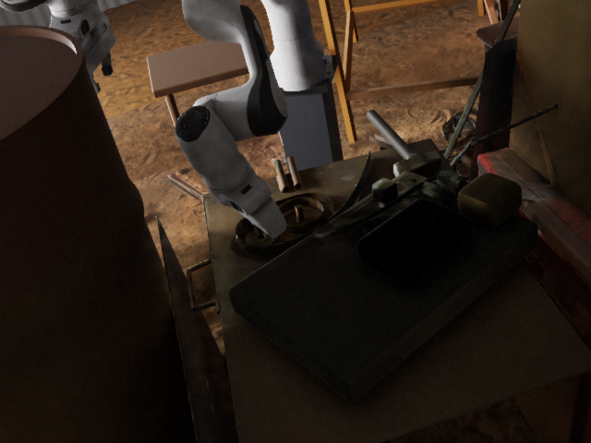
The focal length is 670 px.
Does the sledgehammer located at [429, 160] fall at a range of less than 300 centimetres from the camera?
=> Yes.
What's the camera depth reading for the long straight bar located at [464, 120]? Write numbers in words.
=> One hundred eighty-three centimetres.
Compared with the dark rectangular slab located at [385, 308], is the spiral metal strip located at [282, 203] closer to the camera?
=> No.
What's the depth of the point at [444, 18] in this frame? Write numbers in words.
=> Two hundred ninety-one centimetres.
